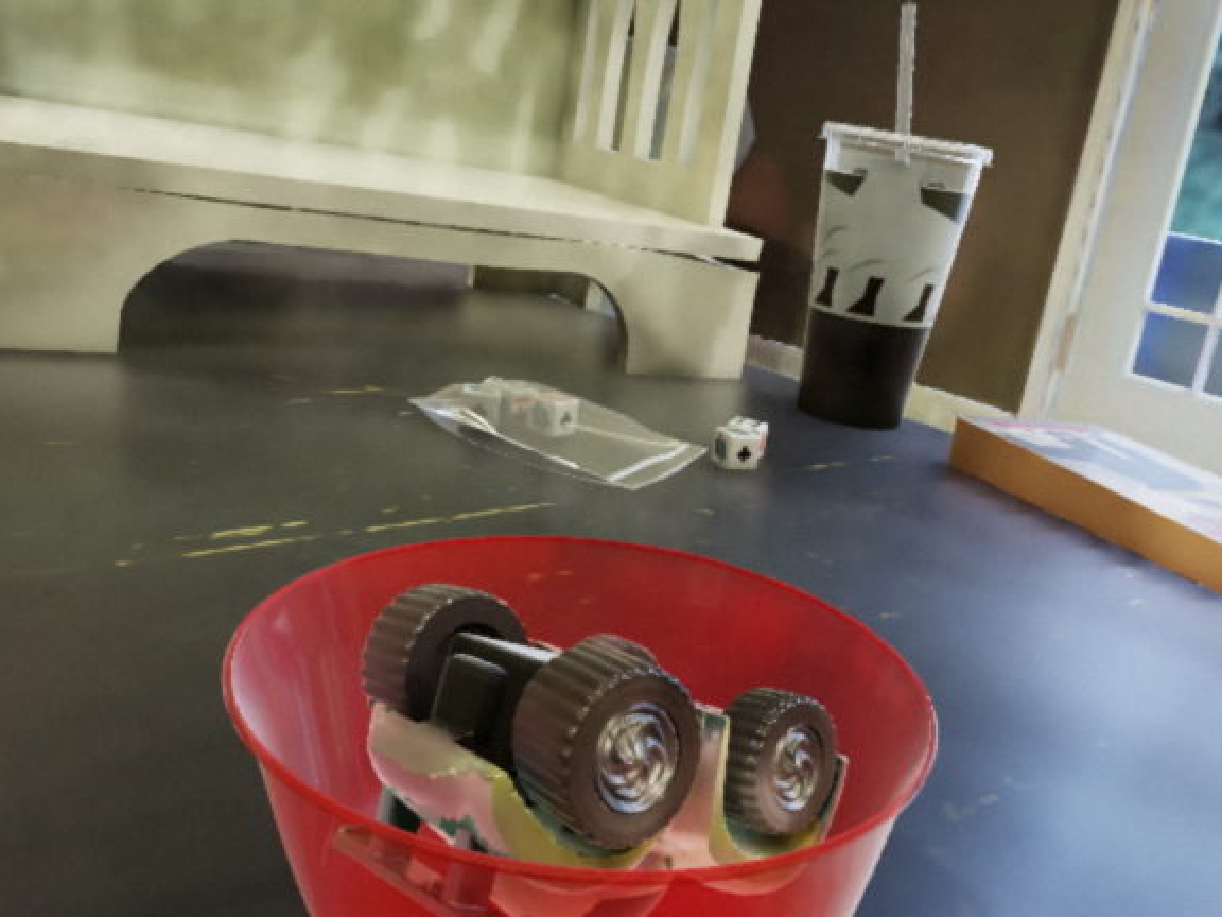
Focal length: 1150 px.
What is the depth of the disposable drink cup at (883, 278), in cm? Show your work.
Actual size ≈ 14.9 cm
Endpoints: (859, 428), (905, 150)
Size in the image = √((905 - 859)² + (428 - 150)²) = 282 px
Distance from the camera = focal length × actual size / size in the image = 1150 × 14.9 / 282 = 60.8 cm
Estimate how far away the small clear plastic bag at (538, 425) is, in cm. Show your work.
Actual size ≈ 10.7 cm
Endpoints: (437, 391), (676, 471)
Size in the image = √((676 - 437)² + (471 - 391)²) = 252 px
Distance from the camera = focal length × actual size / size in the image = 1150 × 10.7 / 252 = 48.8 cm
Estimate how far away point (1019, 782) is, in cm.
28.5
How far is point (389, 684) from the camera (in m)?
0.198
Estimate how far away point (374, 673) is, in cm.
20.1
